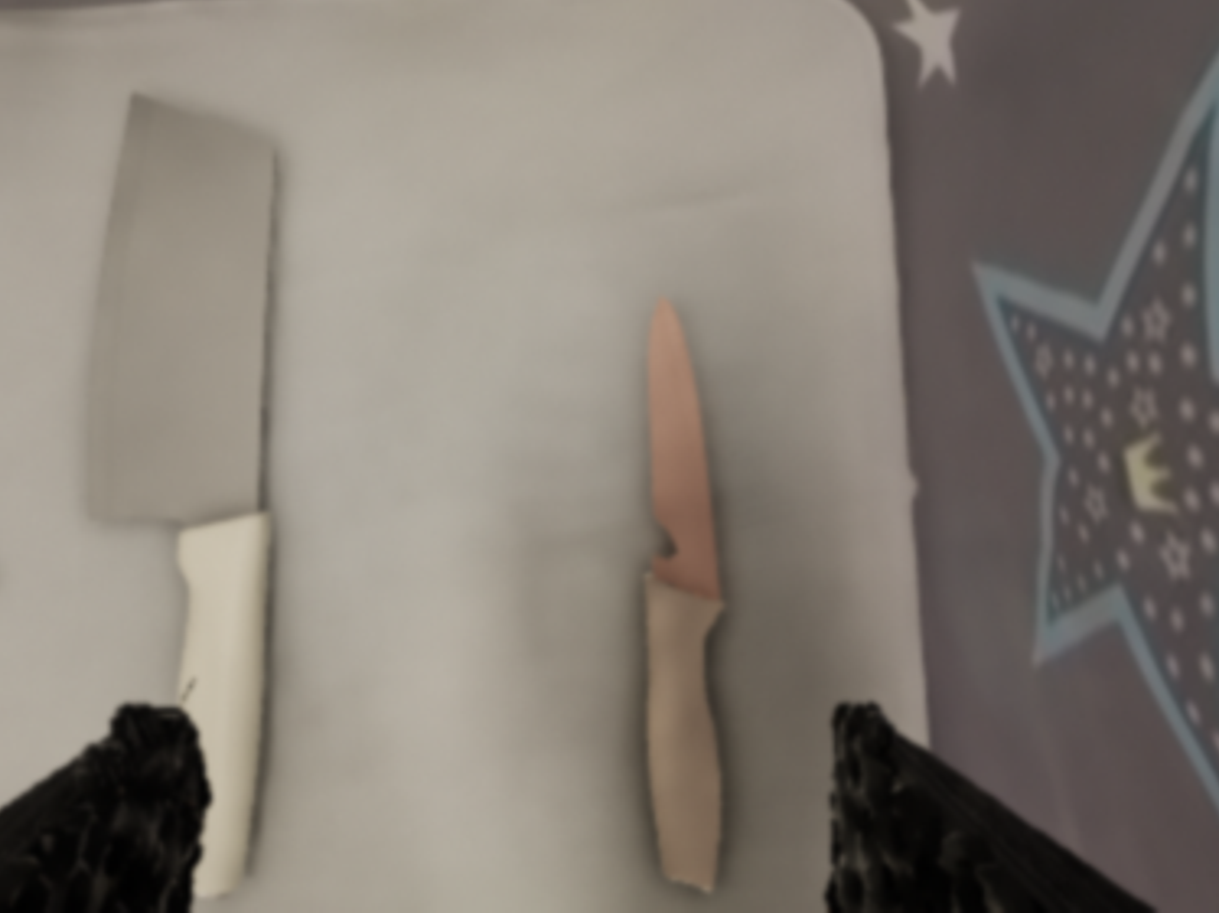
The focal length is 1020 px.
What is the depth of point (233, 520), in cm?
35.4
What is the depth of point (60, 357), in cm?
37.6
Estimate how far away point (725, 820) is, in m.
0.360
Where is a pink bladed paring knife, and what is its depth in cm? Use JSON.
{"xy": [679, 686], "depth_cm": 35.2}
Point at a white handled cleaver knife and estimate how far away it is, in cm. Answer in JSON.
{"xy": [177, 363], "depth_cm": 36.8}
